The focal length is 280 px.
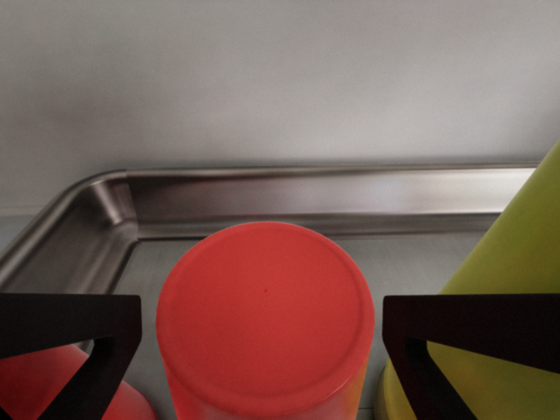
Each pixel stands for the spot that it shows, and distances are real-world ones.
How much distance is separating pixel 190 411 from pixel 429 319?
5.4 cm

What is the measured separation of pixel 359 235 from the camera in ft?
0.784

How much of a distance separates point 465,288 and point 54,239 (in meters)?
0.229

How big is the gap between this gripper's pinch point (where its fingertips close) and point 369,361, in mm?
104

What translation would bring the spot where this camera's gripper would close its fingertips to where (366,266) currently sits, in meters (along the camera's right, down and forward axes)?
(0.070, 0.009, 0.125)

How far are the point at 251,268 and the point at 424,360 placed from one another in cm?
4.9

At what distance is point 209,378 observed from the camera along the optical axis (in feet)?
0.171

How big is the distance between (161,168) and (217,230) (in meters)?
0.070

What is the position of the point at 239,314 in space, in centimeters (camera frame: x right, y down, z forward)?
(-0.9, 2.3, 6.3)

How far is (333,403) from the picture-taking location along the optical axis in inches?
2.10

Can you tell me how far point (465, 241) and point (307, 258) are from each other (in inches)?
8.50

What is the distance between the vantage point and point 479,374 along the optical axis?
0.254 ft

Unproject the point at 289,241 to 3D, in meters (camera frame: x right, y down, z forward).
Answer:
(0.002, 0.009, 0.081)

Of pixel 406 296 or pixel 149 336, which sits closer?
pixel 406 296

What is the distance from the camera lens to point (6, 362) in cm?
6.1

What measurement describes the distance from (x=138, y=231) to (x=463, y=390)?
23.6 cm

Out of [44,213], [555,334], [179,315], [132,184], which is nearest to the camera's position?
[555,334]

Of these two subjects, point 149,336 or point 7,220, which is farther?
point 7,220

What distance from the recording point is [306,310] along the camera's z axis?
64mm

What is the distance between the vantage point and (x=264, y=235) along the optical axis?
83 mm

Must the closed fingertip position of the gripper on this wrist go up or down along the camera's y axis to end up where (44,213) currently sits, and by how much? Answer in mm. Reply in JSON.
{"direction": "up", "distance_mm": 31}

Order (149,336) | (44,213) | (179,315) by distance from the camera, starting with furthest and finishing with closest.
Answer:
1. (44,213)
2. (149,336)
3. (179,315)

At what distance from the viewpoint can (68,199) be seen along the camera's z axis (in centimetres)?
20.4

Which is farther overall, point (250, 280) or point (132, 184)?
point (132, 184)

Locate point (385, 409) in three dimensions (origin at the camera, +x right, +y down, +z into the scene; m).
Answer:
(0.047, 0.091, 0.130)

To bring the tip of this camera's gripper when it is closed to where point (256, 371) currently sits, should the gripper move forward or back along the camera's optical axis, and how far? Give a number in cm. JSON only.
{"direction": "back", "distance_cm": 3.4}

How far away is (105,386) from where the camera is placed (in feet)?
0.221
